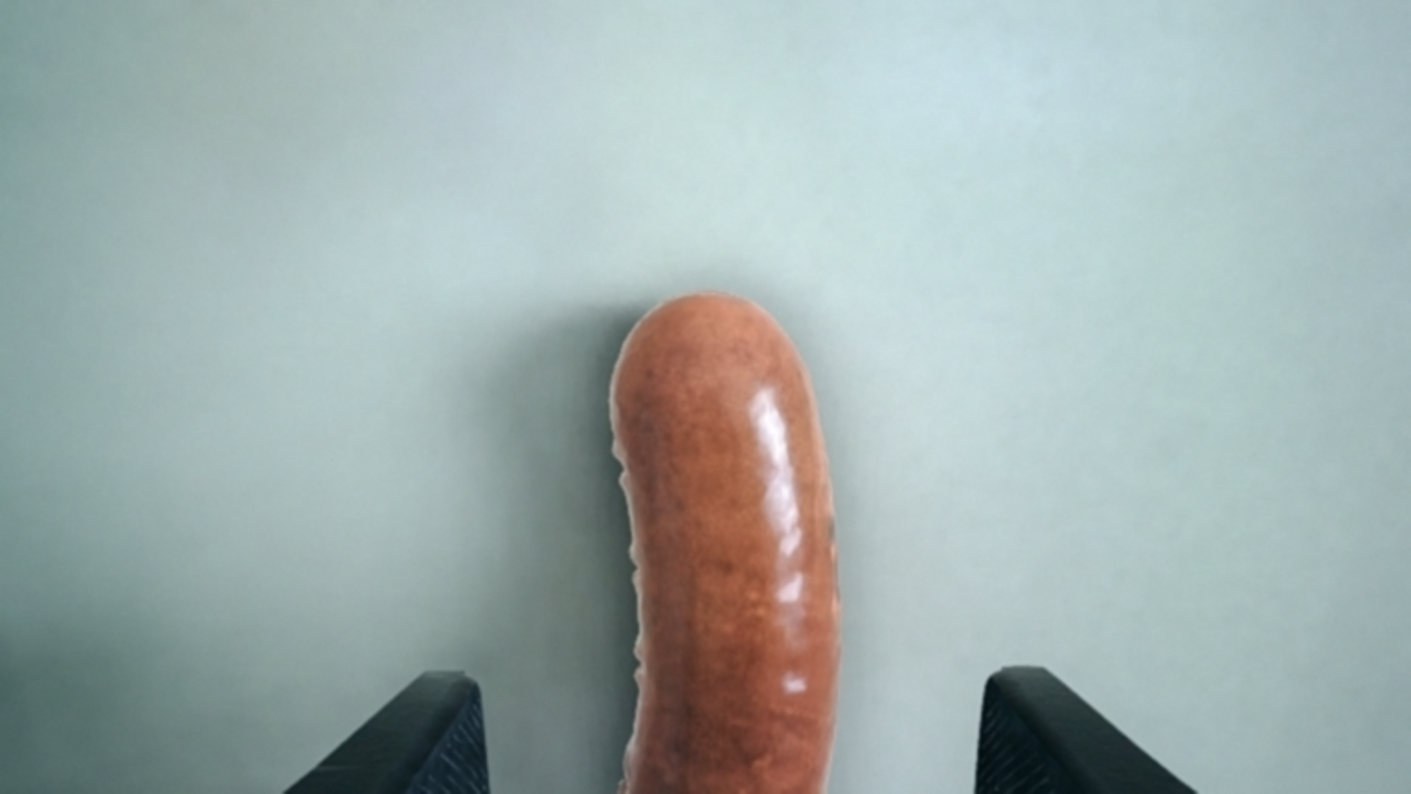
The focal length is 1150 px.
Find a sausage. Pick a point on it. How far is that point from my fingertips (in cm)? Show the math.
Where the fingertips would meet: at (733, 749), depth ~ 11.9 cm
Sausage: at (768, 511), depth ~ 14.5 cm
Forward = object depth - fingertip depth = 14.5 - 11.9 = 2.6 cm
Right of the fingertips ~ 0.5 cm
Down from the fingertips ~ -2.2 cm
Distance = sqrt(forward**2 + right**2 + down**2) = sqrt(2.6**2 + 0.5**2 + (-2.2)**2) = 3.4 cm
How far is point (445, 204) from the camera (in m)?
0.166
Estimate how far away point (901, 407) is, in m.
0.170
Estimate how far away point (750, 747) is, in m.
0.147
